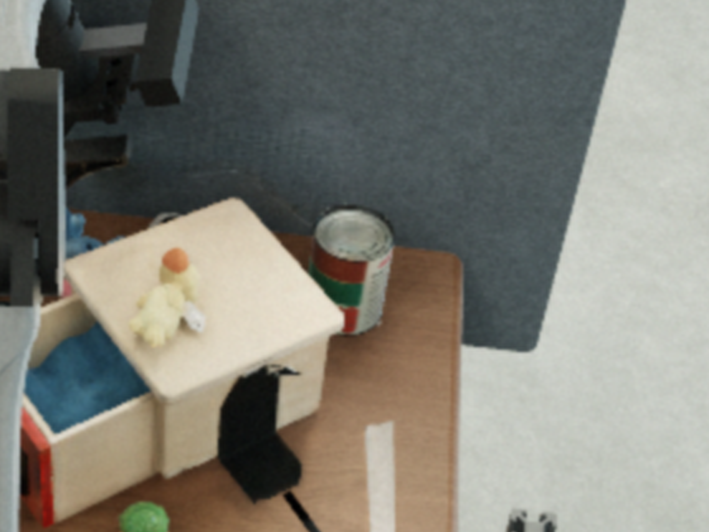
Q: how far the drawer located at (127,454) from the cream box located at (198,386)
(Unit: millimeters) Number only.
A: 77
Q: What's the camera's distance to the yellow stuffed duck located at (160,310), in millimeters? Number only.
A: 1067
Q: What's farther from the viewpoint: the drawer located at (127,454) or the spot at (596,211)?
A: spot at (596,211)
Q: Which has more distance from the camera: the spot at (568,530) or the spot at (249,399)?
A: spot at (568,530)
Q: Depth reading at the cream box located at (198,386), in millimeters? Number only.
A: 1055
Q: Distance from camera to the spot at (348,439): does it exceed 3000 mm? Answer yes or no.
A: No.
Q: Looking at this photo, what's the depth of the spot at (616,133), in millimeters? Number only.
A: 2526
